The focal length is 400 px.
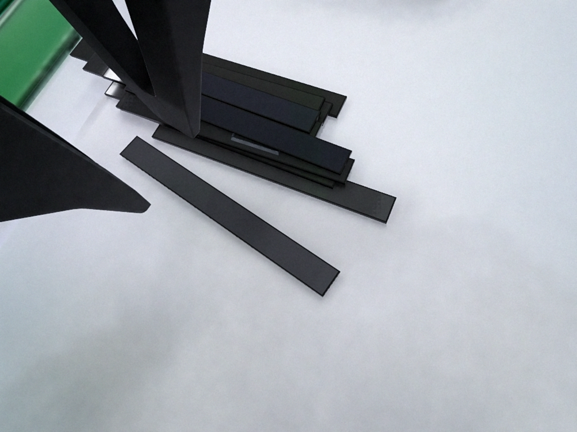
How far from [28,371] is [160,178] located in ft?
0.226

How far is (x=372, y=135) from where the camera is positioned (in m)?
0.135

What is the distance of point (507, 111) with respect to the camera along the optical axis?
0.434ft

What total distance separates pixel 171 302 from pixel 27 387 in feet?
0.153

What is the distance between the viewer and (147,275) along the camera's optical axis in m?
0.125

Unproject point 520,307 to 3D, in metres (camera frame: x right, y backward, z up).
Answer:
(0.063, -0.110, -0.025)

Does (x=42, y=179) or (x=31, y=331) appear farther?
(x=31, y=331)

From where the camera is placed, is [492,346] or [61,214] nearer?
[492,346]

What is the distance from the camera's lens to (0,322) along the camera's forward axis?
124 millimetres

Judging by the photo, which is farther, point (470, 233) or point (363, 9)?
point (363, 9)

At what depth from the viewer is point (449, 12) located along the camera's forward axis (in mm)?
151

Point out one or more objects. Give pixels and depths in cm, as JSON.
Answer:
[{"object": "dark flat strip", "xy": [351, 194], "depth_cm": 12.5}]

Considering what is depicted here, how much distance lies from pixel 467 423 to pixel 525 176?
7.3 centimetres

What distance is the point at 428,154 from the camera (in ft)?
0.426

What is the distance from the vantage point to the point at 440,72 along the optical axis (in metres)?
0.141

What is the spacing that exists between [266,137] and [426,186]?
0.174 ft

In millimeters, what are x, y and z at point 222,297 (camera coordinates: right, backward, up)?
(-20, -120, -24)

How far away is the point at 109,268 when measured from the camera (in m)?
0.127
